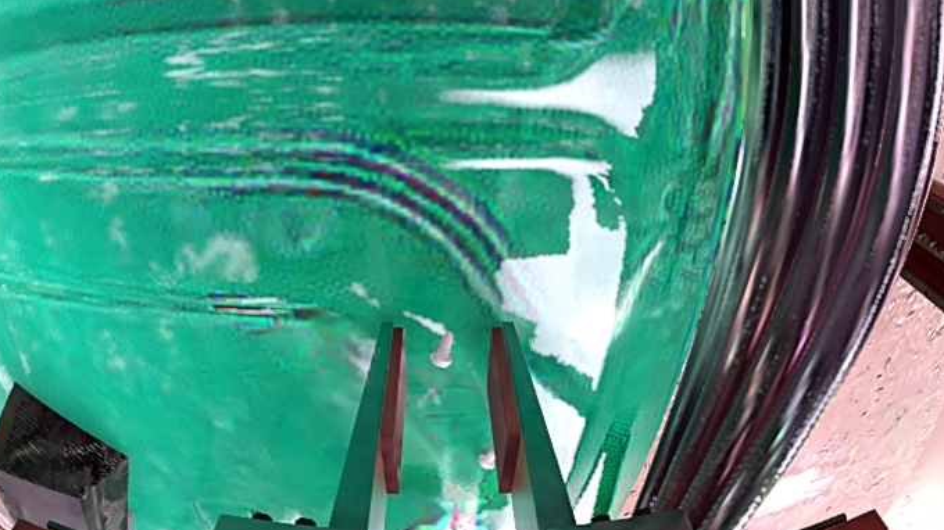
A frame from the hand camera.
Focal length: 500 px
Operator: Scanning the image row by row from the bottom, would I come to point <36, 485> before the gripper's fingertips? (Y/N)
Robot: Y
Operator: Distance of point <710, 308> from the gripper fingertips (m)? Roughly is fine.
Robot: 0.09 meters
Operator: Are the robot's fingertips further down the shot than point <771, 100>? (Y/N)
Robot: Y
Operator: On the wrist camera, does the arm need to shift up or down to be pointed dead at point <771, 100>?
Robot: up
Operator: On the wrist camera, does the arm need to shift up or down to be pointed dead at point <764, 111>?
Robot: up
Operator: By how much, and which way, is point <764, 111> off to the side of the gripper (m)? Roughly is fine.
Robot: right by 0.09 meters
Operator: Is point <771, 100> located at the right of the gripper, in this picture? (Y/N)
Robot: Y
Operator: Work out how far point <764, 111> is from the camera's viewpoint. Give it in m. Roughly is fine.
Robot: 0.12 meters
